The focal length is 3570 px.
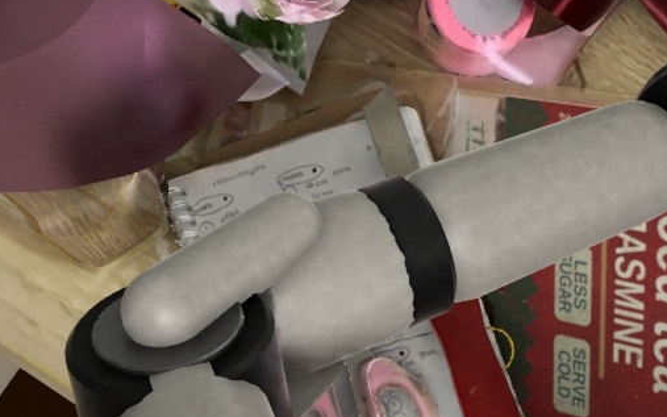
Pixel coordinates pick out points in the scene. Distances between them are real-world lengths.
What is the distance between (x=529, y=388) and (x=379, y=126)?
0.509 feet

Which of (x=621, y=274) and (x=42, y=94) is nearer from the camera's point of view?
(x=42, y=94)

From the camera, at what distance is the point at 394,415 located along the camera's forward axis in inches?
71.52

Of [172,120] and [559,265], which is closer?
[172,120]

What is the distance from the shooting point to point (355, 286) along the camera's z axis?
1508mm

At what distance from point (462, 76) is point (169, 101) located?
226 mm

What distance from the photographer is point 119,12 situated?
1.72 metres

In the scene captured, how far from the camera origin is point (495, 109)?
73.84 inches

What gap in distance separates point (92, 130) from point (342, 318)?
0.862 ft

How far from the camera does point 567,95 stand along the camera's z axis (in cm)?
188.3

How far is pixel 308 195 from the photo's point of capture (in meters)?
1.84

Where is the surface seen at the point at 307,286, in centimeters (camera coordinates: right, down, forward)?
(-1.1, 3.3, 150.2)

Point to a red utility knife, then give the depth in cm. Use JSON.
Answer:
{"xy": [465, 332], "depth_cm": 181.0}

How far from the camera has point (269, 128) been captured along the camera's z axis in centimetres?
186.5

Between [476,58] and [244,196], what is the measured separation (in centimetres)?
14.1

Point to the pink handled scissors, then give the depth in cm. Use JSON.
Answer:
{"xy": [387, 372], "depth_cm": 180.8}

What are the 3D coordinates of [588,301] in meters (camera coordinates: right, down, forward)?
(0.132, 0.048, 1.850)

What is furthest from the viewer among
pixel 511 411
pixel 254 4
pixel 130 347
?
pixel 511 411

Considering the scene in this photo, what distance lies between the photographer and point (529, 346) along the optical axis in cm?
184.0

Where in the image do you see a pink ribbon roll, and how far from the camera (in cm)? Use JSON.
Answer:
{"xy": [475, 26], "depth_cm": 185.1}
